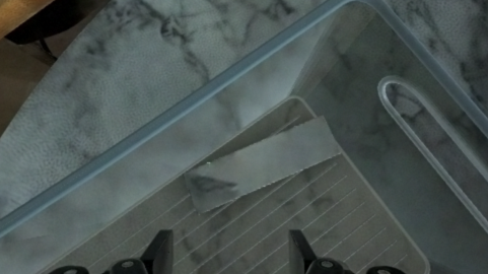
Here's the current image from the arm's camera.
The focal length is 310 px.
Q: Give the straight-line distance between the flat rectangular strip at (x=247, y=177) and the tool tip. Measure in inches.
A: 1.6 inches.
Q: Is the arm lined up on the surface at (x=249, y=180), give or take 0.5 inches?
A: No.
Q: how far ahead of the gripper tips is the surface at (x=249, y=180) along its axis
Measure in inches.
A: 0.9 inches.
